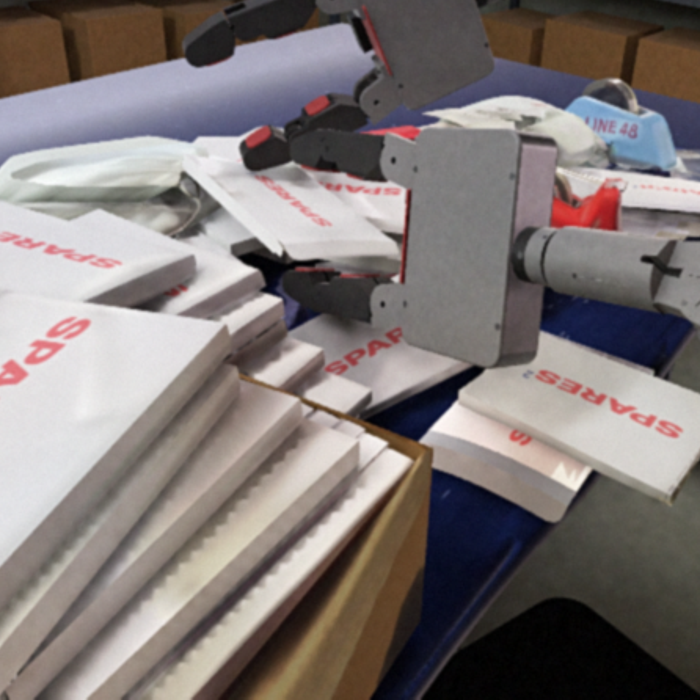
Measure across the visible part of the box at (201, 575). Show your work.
Physical span ≈ 2.9 cm
Edge pixels: (177, 551), (222, 596)
Apparent span = sqrt((222 - 177)^2 + (596 - 551)^2) = 64 px
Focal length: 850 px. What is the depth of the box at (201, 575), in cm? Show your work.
Distance = focal length * physical span / apparent span = 850 * 2.9 / 64 = 38.5 cm
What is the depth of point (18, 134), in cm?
129.8
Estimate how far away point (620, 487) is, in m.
1.810
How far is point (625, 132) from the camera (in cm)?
134.0
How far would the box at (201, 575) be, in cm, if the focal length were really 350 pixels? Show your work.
Distance = focal length * physical span / apparent span = 350 * 2.9 / 64 = 15.9 cm
